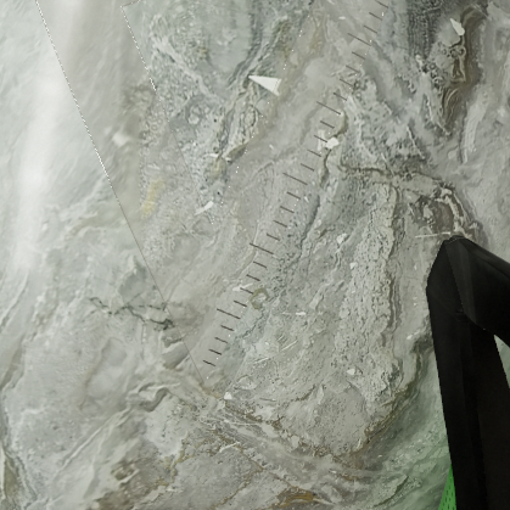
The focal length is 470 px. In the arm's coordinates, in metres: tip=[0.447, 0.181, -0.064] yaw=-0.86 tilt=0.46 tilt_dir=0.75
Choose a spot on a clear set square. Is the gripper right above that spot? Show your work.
Clear set square: pixel (106, 78)
Spot straight below the gripper: (206, 226)
Offset right in the picture ≈ -0.025 m
Offset up in the picture ≈ 0.039 m
Picture right, in the arm's axes = (cos(yaw), sin(yaw)) = (cos(-0.86), sin(-0.86)) = (0.652, -0.758)
Picture up, in the arm's axes = (-sin(yaw), cos(yaw)) = (0.758, 0.652)
Move = offset right · picture right + offset up · picture up = -0.025 · (0.652, -0.758) + 0.039 · (0.758, 0.652) = (0.013, 0.044) m
New position = tip + move = (0.447, 0.181) + (0.013, 0.044) = (0.460, 0.225) m
Length of the move = √(0.013² + 0.044²) = 0.046 m
Lined up (within 0.02 m)? 0.046 ≥ 0.02, so no
